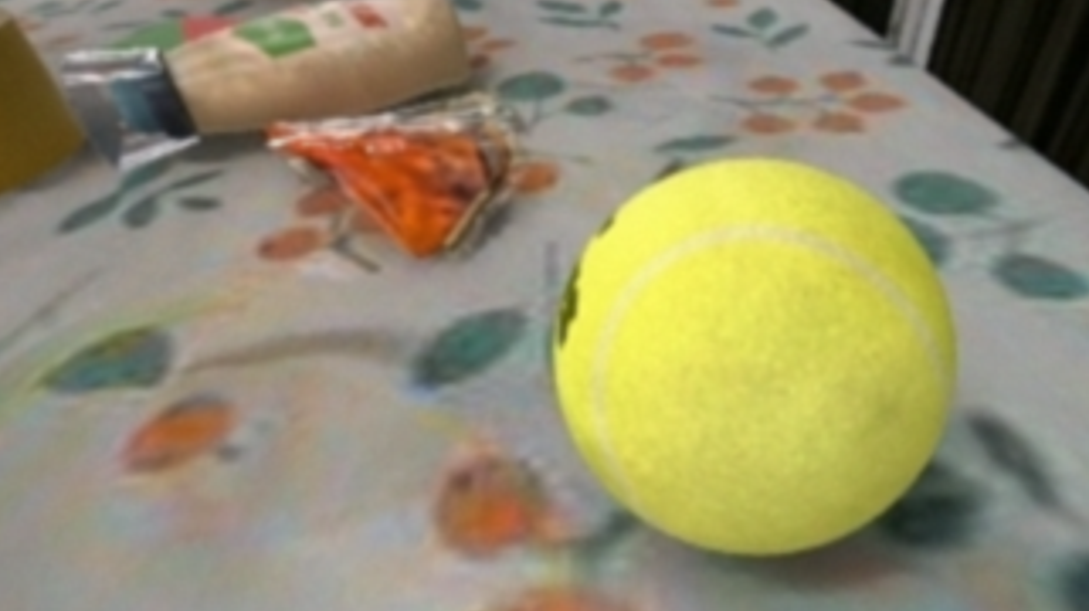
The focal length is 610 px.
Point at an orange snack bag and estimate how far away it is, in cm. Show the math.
Location: (429, 212)
Edge pixels: (325, 196), (528, 166)
Size in the image = sqrt((528 - 325)^2 + (196 - 166)^2) = 205 px
Real size: about 6.4 cm
Distance from the camera = focal length * real size / size in the image = 610 * 6.4 / 205 = 19.0 cm
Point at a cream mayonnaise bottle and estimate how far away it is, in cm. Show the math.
Location: (286, 83)
Edge pixels: (254, 20), (276, 121)
Size in the image = sqrt((276 - 254)^2 + (121 - 20)^2) = 103 px
Real size: about 4.4 cm
Distance from the camera = focal length * real size / size in the image = 610 * 4.4 / 103 = 26.1 cm
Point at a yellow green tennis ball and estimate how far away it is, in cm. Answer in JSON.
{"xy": [792, 385], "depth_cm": 7.5}
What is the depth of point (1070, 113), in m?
0.608
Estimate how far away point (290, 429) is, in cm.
14.3
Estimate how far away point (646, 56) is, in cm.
32.0
